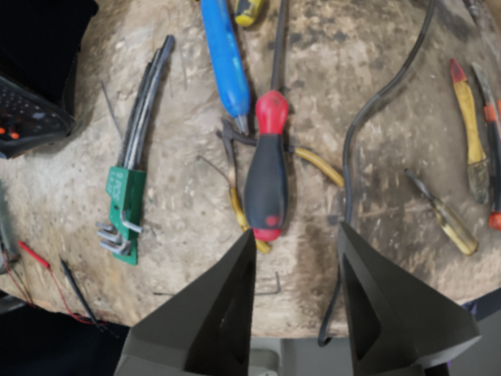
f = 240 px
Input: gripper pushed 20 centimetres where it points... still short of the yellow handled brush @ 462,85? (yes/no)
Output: no
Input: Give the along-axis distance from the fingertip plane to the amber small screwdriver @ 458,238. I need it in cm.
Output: The approach-axis offset between the TCP and the amber small screwdriver @ 458,238 is 3.8 centimetres.
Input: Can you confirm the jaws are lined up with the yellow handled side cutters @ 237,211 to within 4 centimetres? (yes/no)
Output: no
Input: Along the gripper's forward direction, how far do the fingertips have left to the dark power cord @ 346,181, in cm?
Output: The along-axis distance from the fingertips to the dark power cord @ 346,181 works out to 6.6 centimetres.
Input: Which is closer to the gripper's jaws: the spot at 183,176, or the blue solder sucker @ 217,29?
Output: Comparing the spot at 183,176 with the blue solder sucker, the fingertips are nearer to the spot at 183,176.
